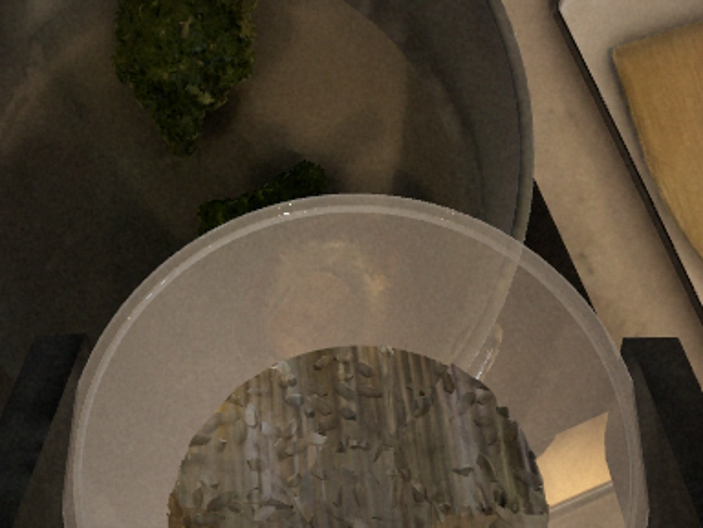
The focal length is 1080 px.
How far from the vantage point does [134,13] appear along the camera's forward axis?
1.153 ft

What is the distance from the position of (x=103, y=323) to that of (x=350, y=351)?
0.221 m

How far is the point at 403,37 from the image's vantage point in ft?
1.226

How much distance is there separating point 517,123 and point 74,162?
0.178 meters

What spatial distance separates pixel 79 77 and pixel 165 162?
4.4 cm

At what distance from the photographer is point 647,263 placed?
16.96 inches

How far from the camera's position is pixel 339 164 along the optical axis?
38.4 cm

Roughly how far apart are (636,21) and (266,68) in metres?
0.153

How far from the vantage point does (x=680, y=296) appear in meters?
0.429

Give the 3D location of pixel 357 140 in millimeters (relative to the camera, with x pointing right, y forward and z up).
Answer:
(2, 385, 44)

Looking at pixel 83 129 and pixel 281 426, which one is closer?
pixel 281 426

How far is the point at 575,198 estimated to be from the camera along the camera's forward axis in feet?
1.426

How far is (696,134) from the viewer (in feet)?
1.374

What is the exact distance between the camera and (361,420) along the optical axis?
16.9 centimetres

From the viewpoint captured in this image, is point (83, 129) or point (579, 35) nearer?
point (83, 129)

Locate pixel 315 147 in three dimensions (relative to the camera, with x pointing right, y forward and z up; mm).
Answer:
(-13, 385, 41)

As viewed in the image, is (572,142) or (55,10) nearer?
(55,10)

